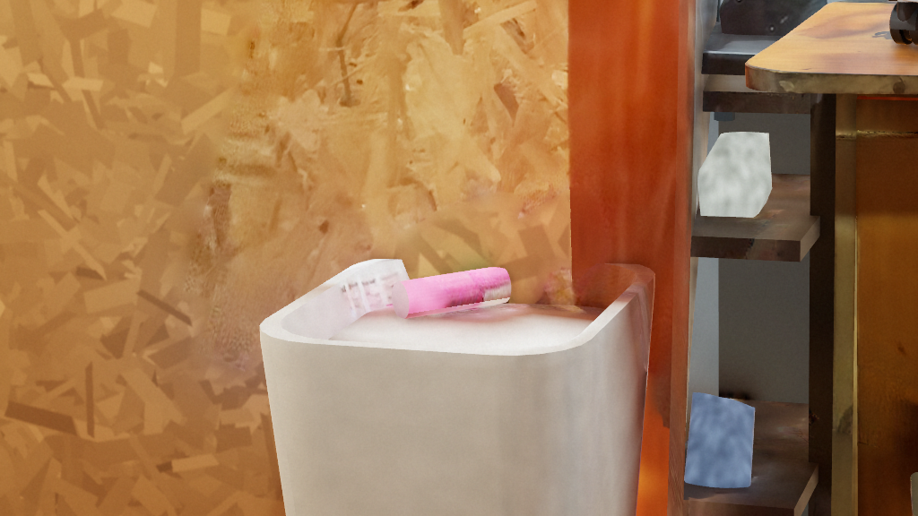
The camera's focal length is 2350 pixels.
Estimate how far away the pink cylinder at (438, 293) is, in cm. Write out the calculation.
True size ≈ 10.4 cm
Edges: (391, 301), (510, 283)
Size in the image = √((510 - 391)² + (301 - 283)²) = 120 px
Depth = focal length · true size / size in the image = 2350 · 10.4 / 120 = 203.7 cm
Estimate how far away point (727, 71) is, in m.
2.21
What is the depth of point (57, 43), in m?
2.04
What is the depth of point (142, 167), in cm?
205.0
